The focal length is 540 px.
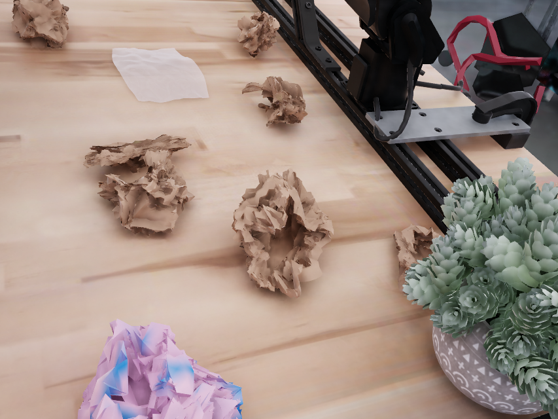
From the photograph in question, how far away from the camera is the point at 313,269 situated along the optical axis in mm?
381

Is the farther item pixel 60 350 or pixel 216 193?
pixel 216 193

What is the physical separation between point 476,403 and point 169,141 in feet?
1.019

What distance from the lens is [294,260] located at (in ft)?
1.306

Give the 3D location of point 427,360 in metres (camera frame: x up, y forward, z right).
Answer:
(-0.102, 0.366, 0.101)

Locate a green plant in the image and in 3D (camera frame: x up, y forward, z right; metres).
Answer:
(513,292), at (-0.050, 0.324, 0.141)

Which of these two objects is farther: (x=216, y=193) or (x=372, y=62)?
(x=372, y=62)

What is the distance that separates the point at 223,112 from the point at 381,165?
0.556 ft

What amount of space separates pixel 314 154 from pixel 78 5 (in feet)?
1.280

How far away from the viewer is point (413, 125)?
55.3cm

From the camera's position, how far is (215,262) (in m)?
0.399

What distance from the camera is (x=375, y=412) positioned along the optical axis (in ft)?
1.081

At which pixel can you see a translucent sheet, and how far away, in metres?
(167, 82), 0.569 metres

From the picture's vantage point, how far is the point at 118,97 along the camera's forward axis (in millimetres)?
542

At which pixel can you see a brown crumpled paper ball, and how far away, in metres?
(282, 251), 0.411 metres

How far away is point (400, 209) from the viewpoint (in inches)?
19.12

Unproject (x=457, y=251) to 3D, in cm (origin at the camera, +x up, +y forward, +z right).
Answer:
(-2.4, 30.6, 10.1)

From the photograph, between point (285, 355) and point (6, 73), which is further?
point (6, 73)

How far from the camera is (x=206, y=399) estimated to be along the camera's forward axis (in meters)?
0.251

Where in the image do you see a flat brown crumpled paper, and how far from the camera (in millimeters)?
[110, 156], 428 millimeters

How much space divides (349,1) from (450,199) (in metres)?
0.271
